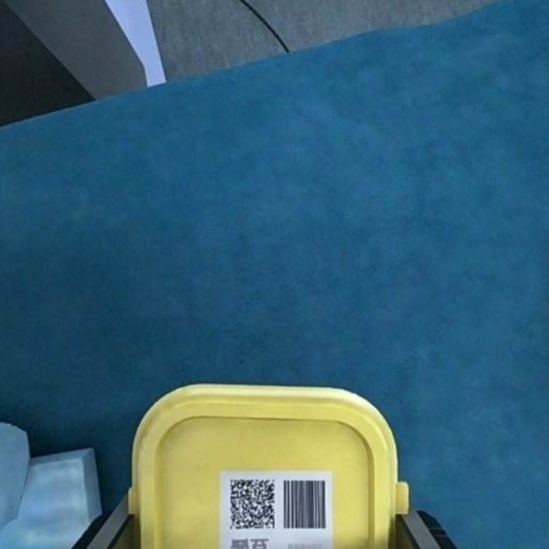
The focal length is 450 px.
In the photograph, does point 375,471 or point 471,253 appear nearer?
point 375,471

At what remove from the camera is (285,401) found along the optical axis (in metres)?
0.13

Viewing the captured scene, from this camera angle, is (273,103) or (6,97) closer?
(273,103)

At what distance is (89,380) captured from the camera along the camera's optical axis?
22.9 cm

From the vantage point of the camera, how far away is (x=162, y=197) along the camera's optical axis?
23.3 centimetres

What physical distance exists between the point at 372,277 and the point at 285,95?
10.6 centimetres

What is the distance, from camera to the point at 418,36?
0.774 ft

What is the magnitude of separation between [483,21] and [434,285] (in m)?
0.14

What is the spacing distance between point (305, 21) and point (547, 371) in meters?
1.01

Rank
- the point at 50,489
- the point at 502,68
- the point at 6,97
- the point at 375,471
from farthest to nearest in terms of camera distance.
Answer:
1. the point at 6,97
2. the point at 502,68
3. the point at 50,489
4. the point at 375,471

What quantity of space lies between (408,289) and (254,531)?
0.460 ft

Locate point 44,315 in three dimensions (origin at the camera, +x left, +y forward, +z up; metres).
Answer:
(0.118, 0.231, -0.021)

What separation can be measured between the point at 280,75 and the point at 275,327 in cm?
13.1

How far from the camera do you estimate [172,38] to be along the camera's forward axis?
1.02 metres

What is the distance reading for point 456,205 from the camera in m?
0.23

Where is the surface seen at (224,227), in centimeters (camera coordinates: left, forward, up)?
(2.6, 23.2, 2.4)

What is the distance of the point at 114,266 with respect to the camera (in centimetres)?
23.2

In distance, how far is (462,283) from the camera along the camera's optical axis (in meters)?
0.23

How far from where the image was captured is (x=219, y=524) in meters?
0.13

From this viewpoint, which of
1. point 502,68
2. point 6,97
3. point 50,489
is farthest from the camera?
point 6,97

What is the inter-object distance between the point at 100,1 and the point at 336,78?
1.073 feet

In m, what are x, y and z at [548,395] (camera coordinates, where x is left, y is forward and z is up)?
(-0.135, 0.224, -0.060)
